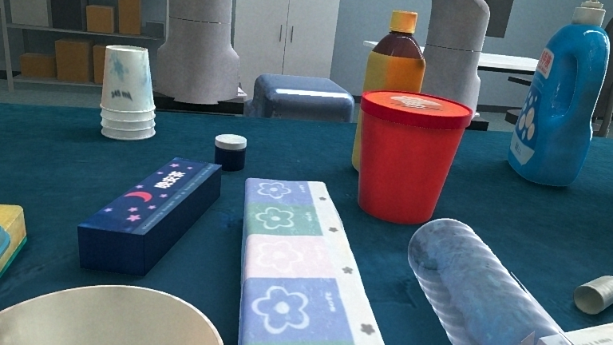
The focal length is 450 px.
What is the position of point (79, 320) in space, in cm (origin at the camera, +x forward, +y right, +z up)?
(23.3, -11.7, -7.6)

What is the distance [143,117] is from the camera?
2.069ft

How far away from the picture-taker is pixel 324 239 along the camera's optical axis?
0.33m

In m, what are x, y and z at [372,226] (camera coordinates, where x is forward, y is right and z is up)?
(0.467, 0.068, -0.056)

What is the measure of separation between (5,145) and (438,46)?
74.2 cm

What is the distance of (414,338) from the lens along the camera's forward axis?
1.030 ft

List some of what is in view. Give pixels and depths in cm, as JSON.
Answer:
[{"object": "translucent bottle", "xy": [496, 313], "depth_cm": 26.1}, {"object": "dark blue box", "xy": [143, 216], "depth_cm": 35.4}, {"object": "blue detergent jug", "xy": [553, 123], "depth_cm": 61.3}, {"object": "red bucket", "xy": [412, 168], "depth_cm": 45.1}]

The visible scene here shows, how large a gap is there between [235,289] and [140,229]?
8.4 centimetres

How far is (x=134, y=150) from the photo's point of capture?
59.4cm

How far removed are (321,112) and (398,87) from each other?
0.45 meters

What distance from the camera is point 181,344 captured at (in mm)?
229

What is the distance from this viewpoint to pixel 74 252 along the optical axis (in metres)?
0.36

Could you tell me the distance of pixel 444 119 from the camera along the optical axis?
16.78 inches

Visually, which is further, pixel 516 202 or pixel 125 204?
pixel 516 202

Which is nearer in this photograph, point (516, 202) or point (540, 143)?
point (516, 202)

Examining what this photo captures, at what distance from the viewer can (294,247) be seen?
1.045ft

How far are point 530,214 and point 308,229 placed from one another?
33.5 cm

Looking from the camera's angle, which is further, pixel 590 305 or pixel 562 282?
pixel 562 282
